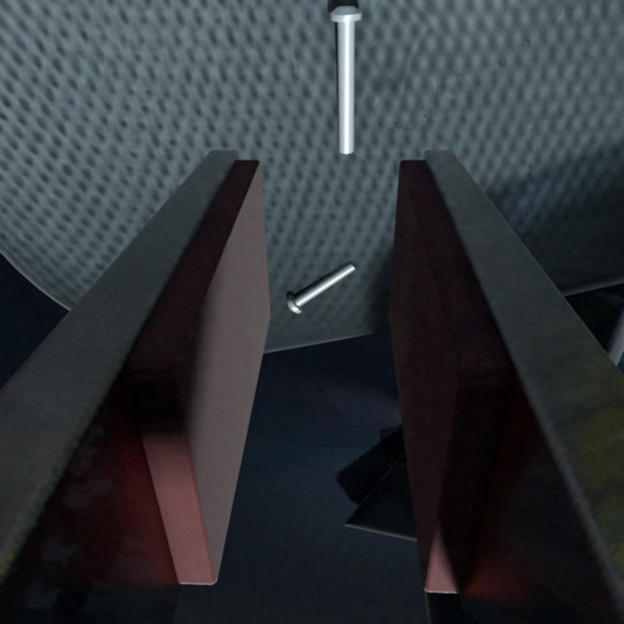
> Point (233, 51), left of the hand or right of it?
left
> Fingertips to the silver screw at (347, 44), what's the distance (centimetres)? Just the number.
8.3
> The distance from the gripper fingertips to point (371, 134) is what (centimetres)? Just the number.
8.8
> How much farther forward along the approach axis is point (233, 51) than the fingertips (centimetres)? Just the number.
8.6
> Forward gap along the gripper's pointing direction between gripper tips and point (596, 89) (centimetres)? Just the number.
9.0
> Determine the left-right offset of point (596, 89) from the fingertips. Answer in centimetres. Just the number. Use signs: + is left.
-6.9
